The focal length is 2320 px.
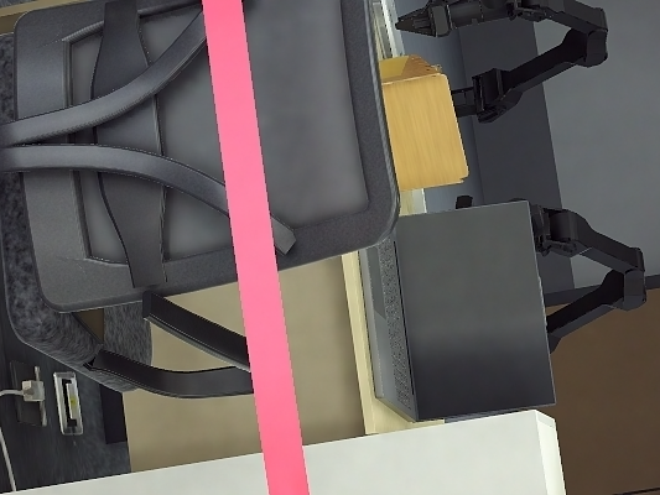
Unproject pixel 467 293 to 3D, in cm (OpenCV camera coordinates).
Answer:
(23.0, 7.8, 388.0)

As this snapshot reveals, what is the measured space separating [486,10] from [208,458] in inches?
39.97

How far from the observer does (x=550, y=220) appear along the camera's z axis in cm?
413.5

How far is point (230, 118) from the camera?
8.937ft

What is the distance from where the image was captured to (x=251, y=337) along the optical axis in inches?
105.40

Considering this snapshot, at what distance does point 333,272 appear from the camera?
3.698m

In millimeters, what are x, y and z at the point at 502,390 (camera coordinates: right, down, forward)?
(285, 237, 3834)

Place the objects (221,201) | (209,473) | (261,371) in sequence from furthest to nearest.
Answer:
(209,473) → (221,201) → (261,371)

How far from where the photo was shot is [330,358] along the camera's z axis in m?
3.679

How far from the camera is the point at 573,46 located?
439.7 cm

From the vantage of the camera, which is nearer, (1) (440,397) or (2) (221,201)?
(2) (221,201)

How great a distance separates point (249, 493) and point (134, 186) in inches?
31.92

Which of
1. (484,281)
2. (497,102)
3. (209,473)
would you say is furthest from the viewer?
(497,102)

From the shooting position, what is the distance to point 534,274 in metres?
3.881

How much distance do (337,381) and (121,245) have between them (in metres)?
0.770

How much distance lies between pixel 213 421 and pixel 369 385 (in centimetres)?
27.9

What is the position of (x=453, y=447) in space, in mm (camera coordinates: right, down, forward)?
(190, 306, 3550)

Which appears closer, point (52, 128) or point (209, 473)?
point (52, 128)

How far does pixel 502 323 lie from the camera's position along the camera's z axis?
3.863 metres

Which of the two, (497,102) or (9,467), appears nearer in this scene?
(9,467)

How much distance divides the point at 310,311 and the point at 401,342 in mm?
203

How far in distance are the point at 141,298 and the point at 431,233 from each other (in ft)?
3.374

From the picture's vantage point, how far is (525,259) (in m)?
3.888
